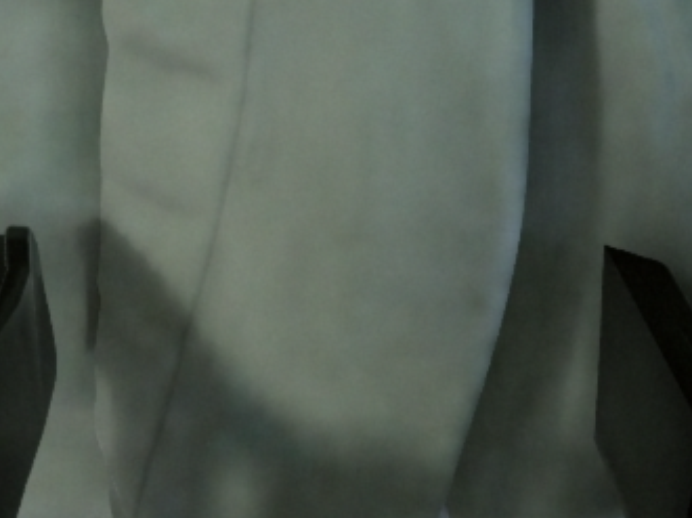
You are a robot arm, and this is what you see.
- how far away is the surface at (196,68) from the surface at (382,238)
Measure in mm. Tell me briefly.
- Just about 27 mm.
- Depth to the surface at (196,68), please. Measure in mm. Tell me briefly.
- 115 mm from the camera.
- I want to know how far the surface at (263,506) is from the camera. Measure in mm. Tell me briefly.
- 120 mm or so.
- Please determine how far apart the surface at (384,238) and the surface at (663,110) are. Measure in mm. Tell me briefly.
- 33 mm
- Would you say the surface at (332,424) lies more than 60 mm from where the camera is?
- yes
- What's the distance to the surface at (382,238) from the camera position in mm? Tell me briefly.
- 109 mm.
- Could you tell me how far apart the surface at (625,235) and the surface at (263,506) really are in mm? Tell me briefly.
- roughly 49 mm
